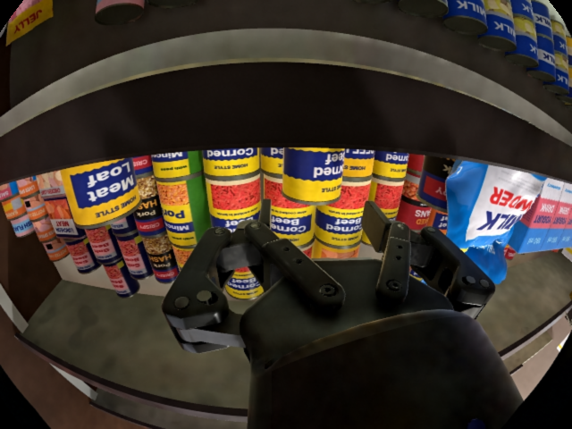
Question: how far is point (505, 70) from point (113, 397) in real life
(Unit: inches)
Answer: Around 49.4 in.

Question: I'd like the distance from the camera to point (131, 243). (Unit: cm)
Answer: Around 29.4 cm.

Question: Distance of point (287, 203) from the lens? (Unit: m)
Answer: Around 0.254 m.

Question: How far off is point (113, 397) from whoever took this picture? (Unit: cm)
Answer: Around 41.5 cm.

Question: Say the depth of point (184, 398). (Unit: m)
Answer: Around 0.236 m.

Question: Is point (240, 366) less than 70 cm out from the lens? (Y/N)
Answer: Y.

